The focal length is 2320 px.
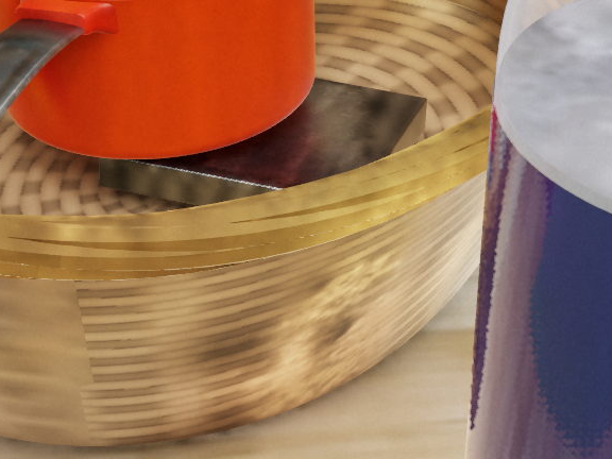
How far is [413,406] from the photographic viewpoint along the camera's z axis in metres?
0.389

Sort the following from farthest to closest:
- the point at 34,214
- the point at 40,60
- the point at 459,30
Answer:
the point at 459,30
the point at 34,214
the point at 40,60

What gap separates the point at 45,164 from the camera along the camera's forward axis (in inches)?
17.33

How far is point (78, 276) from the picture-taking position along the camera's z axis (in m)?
0.316

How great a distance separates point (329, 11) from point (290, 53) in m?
0.073

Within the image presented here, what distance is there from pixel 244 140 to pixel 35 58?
0.055m

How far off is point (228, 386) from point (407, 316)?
3.8 cm

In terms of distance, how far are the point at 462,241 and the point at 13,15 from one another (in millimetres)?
93

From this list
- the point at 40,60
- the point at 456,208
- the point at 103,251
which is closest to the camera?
the point at 103,251

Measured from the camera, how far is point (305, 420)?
38.5cm

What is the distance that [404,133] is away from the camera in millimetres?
436

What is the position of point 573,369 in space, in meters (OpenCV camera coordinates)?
(0.023, 0.012, 0.201)

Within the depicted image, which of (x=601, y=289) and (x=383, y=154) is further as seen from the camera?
(x=383, y=154)

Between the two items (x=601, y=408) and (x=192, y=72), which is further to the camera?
(x=192, y=72)

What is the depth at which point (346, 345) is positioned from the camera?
0.378 m

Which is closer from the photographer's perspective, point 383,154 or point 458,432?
point 458,432

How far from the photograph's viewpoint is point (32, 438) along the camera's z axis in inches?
14.77

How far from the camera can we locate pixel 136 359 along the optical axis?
1.154 ft

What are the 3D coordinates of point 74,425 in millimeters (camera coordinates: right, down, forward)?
(-37, 31, 370)

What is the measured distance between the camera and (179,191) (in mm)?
424

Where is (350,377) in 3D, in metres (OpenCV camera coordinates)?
(0.007, 0.025, 0.391)

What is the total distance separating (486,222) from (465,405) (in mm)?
181
